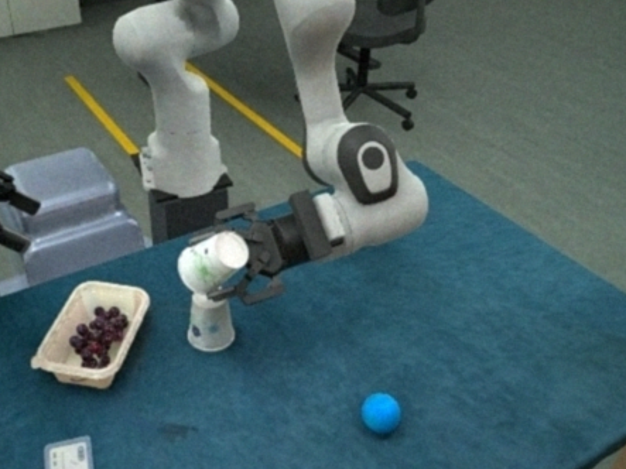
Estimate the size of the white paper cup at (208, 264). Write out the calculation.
Real size ~ 10.0 cm
Edges: (182, 278), (247, 245)
Apparent size = sqrt((247 - 182)**2 + (278 - 245)**2) = 73 px
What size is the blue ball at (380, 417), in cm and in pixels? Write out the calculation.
Real size ~ 4.8 cm
Edges: (380, 394), (380, 432)
Apparent size = 432 - 394 = 38 px
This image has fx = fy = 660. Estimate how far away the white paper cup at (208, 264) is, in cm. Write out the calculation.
Distance from the camera = focal length * real size / apparent size = 660 * 10.0 / 73 = 90.4 cm
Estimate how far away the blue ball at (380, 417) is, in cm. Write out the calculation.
Distance from the camera = focal length * real size / apparent size = 660 * 4.8 / 38 = 83.4 cm
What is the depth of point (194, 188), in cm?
136.0
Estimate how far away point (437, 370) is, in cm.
97.5
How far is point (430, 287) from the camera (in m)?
1.13
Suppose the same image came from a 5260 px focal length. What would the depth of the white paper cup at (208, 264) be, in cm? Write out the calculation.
Distance from the camera = focal length * real size / apparent size = 5260 * 10.0 / 73 = 720.5 cm
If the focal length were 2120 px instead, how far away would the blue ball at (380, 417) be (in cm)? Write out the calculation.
Distance from the camera = focal length * real size / apparent size = 2120 * 4.8 / 38 = 267.8 cm
